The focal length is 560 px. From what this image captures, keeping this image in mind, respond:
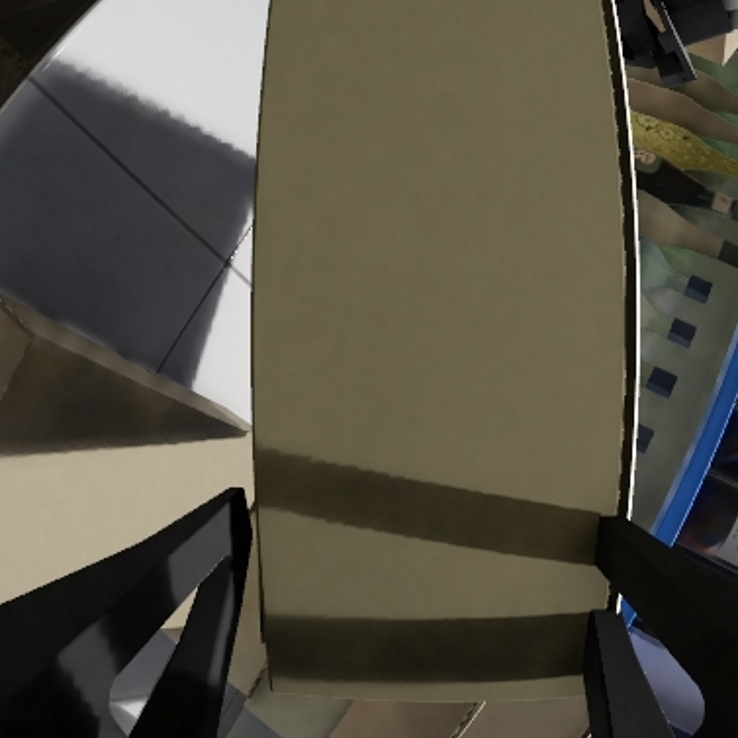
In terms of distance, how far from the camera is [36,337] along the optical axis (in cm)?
20.9

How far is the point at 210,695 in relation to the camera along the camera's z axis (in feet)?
0.29

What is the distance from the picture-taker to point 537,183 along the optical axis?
0.305ft

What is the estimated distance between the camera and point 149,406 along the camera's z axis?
0.915 ft

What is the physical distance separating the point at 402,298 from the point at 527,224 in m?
0.03

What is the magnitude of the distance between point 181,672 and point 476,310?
0.09 meters

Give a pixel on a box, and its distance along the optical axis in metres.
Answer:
(476,457), 0.096 metres

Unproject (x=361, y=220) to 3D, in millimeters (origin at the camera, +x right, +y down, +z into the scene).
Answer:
(-2, -26, 96)

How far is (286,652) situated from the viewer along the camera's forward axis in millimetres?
101

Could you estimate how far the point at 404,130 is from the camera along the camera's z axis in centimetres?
9.5

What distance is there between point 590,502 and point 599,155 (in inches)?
2.48

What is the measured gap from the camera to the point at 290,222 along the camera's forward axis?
0.10 metres

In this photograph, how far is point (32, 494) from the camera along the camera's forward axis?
233mm

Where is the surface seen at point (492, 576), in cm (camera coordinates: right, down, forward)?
(2.2, 3.8, 9.6)

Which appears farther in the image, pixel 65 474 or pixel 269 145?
pixel 65 474

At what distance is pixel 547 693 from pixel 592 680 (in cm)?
1.1

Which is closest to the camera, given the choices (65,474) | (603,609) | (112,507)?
(603,609)

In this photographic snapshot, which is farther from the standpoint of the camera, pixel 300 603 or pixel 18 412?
pixel 18 412
